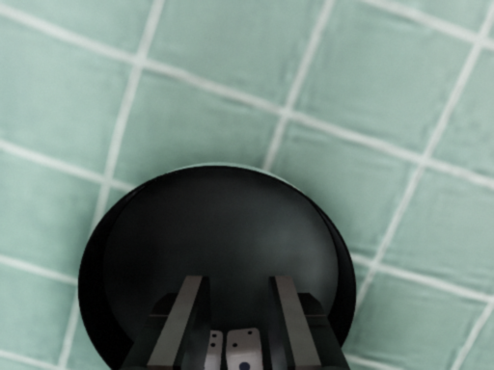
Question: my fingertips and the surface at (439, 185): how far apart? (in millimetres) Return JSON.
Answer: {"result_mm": 78}

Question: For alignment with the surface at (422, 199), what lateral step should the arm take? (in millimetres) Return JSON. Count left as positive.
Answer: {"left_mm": -61}

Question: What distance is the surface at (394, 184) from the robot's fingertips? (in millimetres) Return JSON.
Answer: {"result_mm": 65}

